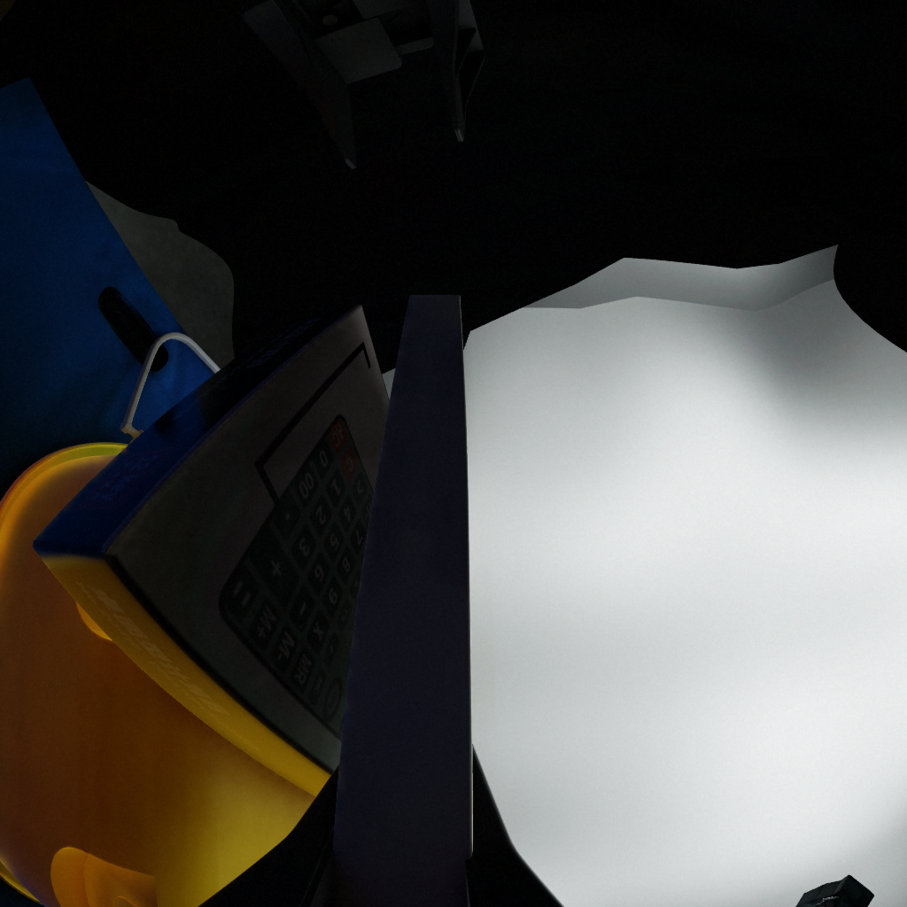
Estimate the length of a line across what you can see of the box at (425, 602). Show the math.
Actual size ≈ 1.9 cm
Edge pixels: (357, 598), (470, 606)
Size in the image = √((470 - 357)² + (606 - 598)²) = 113 px
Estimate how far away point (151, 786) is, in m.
0.081
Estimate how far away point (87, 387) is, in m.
0.190
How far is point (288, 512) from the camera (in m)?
0.108
